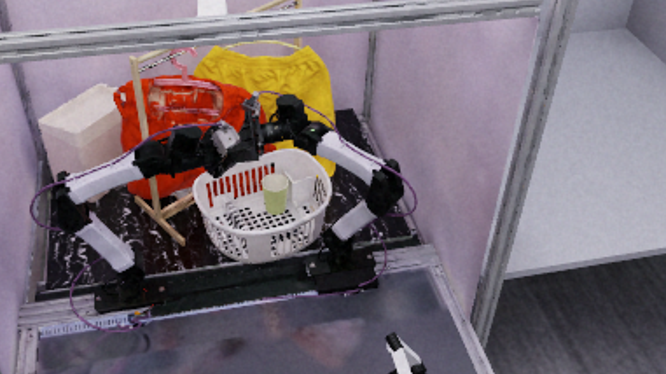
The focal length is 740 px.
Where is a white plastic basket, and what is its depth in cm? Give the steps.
Position in the image: (299, 175)
Opposite edges: (204, 228), (332, 186)
Span in pixels = sqrt((332 - 204)^2 + (228 - 186)^2) = 135 px
Actual span ≈ 40.4 cm
Distance from the camera = focal length * actual span / span in pixels = 740 * 40.4 / 135 = 221.5 cm
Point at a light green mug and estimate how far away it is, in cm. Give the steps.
Position in the image: (275, 187)
Opposite edges: (275, 173), (275, 214)
Span in pixels = 214 - 173 = 41 px
Actual span ≈ 13.2 cm
Distance from the camera = focal length * actual span / span in pixels = 740 * 13.2 / 41 = 238.2 cm
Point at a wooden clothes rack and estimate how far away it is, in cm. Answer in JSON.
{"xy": [175, 208], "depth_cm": 236.6}
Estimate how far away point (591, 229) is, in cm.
237.5
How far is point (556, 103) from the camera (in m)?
2.914
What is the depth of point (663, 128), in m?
2.803
